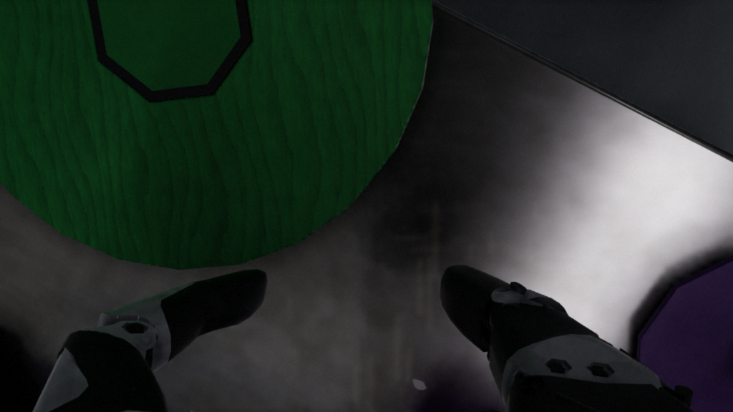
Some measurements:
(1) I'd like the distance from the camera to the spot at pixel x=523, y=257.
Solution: 207 millimeters.
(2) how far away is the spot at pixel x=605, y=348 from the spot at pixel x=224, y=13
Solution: 126 millimeters.
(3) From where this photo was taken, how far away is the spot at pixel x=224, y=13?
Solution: 182 millimeters.
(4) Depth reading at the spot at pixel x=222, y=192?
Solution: 191 millimeters.
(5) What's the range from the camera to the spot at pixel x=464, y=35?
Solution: 193 millimeters.
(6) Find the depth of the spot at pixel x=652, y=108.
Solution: 899 millimeters.
